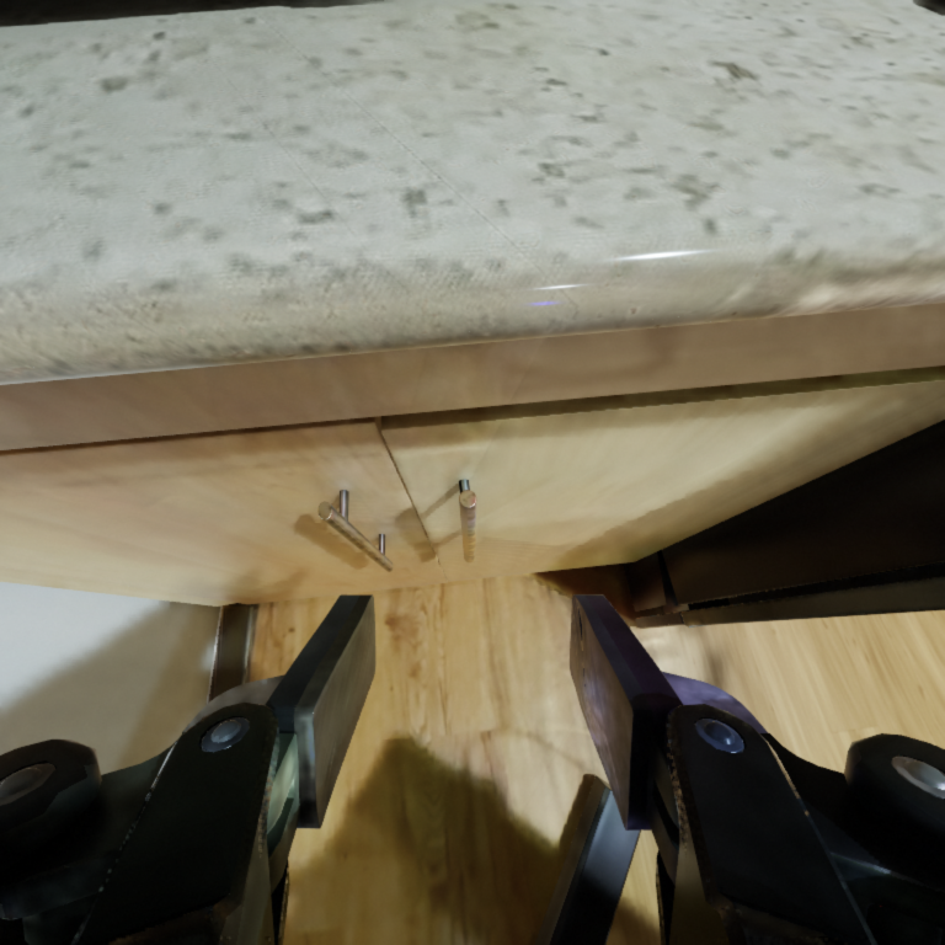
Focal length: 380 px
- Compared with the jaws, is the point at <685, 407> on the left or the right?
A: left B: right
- B
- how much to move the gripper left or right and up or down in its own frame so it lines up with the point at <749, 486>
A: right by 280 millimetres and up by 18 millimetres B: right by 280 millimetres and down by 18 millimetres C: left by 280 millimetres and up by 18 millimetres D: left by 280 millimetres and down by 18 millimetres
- B
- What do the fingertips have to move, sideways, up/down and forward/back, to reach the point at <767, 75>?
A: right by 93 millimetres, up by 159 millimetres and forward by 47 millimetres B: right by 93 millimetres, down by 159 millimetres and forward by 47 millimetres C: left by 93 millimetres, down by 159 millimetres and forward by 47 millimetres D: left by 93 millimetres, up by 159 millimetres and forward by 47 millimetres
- A
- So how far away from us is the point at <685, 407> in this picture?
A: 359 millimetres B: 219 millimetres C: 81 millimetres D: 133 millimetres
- B
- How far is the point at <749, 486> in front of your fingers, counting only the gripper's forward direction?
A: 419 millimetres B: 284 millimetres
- B
